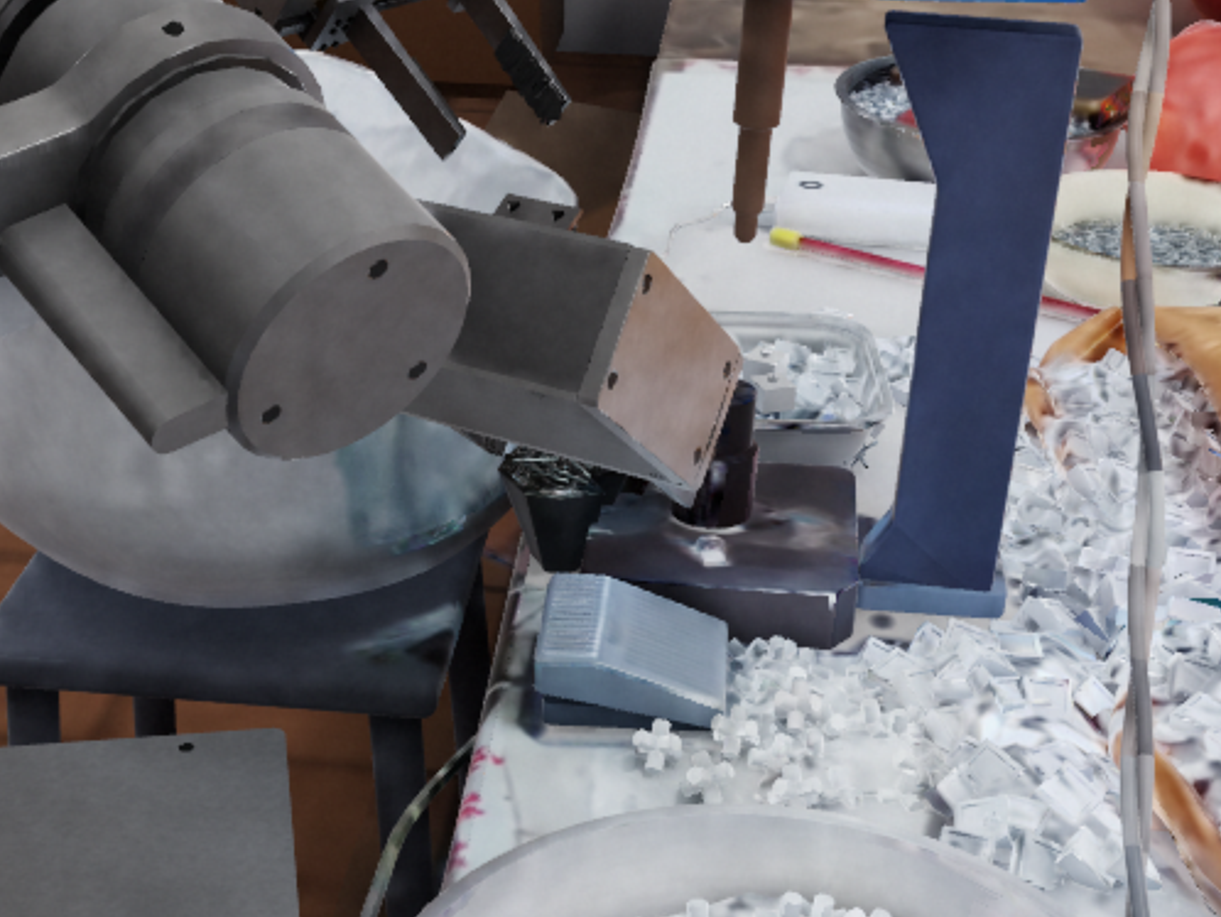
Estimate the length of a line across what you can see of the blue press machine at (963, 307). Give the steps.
Actual size ≈ 24.8 cm
Edges: (942, 588), (985, 17)
Size in the image = sqrt((985 - 942)^2 + (588 - 17)^2) = 573 px
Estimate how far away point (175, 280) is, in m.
0.374
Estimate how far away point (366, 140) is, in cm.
140.4
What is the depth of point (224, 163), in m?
0.374
